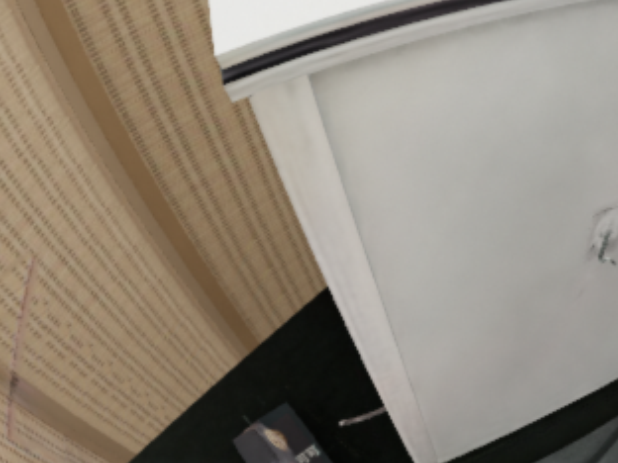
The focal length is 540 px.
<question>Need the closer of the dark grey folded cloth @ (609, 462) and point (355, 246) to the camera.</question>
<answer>point (355, 246)</answer>
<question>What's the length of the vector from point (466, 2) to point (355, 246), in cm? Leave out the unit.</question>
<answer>14</answer>
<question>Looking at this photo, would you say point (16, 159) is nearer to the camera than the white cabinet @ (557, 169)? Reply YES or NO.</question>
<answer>NO</answer>
